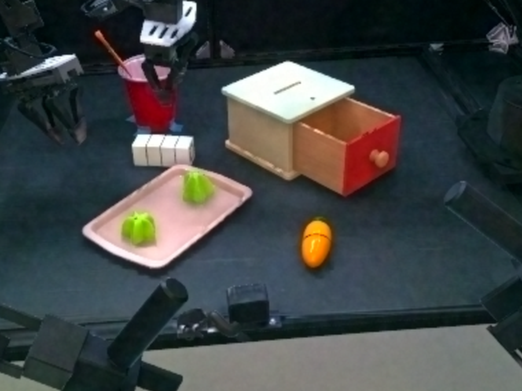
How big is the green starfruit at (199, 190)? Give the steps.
Real size ≈ 4.5 cm
Endpoints: (199, 173), (199, 204)
Size in pixels = 204 - 173 = 31 px
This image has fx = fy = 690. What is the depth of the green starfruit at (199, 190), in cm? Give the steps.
Distance = focal length × real size / size in pixels = 690 × 4.5 / 31 = 100.2 cm
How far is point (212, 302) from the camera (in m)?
0.829
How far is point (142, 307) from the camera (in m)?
0.505
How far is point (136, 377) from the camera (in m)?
0.545
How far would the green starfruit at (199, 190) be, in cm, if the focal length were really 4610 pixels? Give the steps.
Distance = focal length × real size / size in pixels = 4610 × 4.5 / 31 = 669.2 cm
